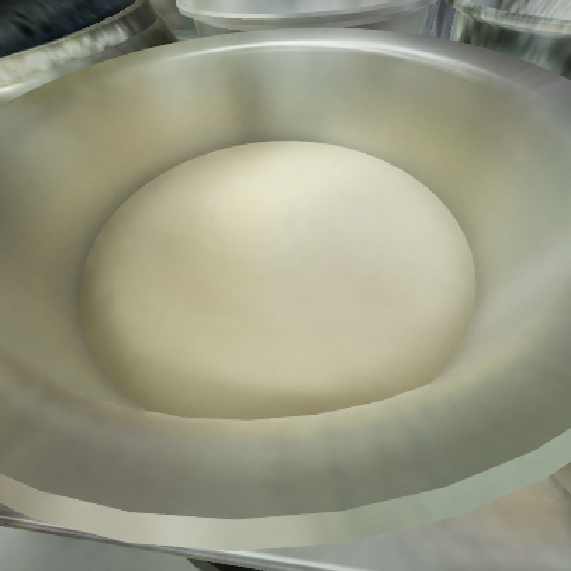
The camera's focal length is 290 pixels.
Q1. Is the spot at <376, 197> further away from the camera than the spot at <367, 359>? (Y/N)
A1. Y.

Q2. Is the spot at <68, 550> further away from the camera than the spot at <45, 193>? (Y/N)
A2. Y.

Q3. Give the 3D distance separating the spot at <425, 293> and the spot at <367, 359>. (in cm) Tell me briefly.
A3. Somewhere around 2 cm.

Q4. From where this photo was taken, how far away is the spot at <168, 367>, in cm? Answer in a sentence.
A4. It's roughly 6 cm from the lens.

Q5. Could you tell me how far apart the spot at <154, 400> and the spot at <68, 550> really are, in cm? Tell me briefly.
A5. roughly 100 cm

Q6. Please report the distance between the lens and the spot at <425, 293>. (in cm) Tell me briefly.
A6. Around 7 cm.

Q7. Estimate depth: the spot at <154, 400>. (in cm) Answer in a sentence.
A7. I'd say 6 cm.

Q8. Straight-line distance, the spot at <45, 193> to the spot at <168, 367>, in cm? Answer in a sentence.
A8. My estimate is 5 cm.

